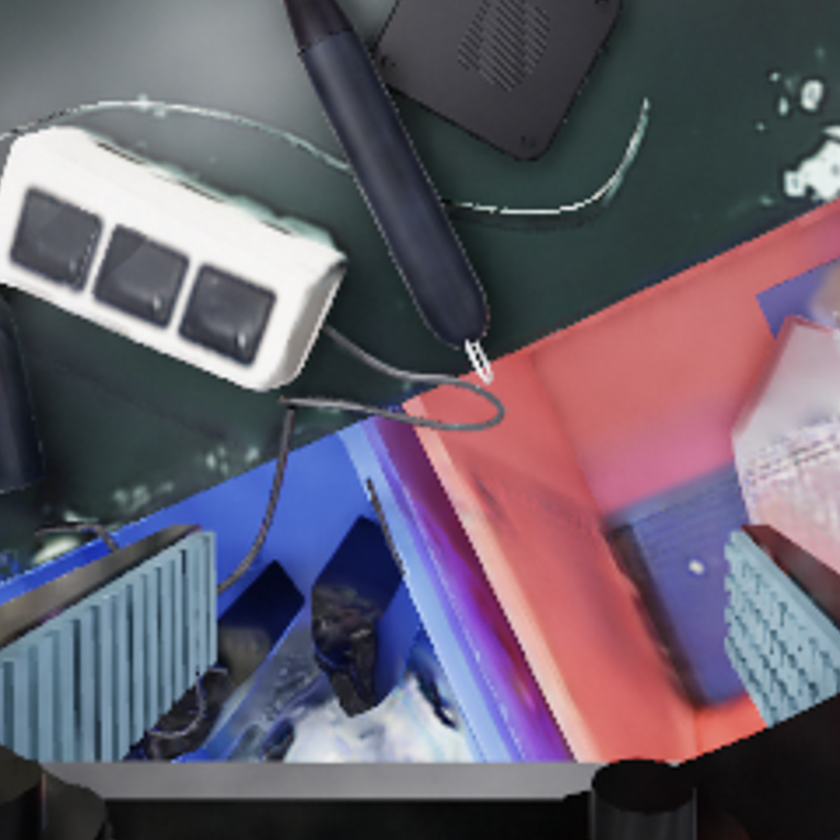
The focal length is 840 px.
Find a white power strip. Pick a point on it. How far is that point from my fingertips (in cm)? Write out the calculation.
Where the fingertips would meet: pixel (477, 570), depth ≈ 15.6 cm
White power strip: pixel (225, 309), depth ≈ 42.9 cm
Forward = object depth − fingertip depth = 42.9 − 15.6 = 27.3 cm
Right of the fingertips ≈ -14.9 cm
Down from the fingertips ≈ -5.8 cm
Straight-line distance = √(forward² + right² + down²) = √(27.3² + (-14.9)² + (-5.8)²) = 31.6 cm
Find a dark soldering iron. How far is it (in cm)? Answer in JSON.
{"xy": [425, 229], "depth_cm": 43.0}
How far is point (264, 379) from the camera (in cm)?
43.3
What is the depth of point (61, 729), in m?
0.096
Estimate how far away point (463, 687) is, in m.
0.576
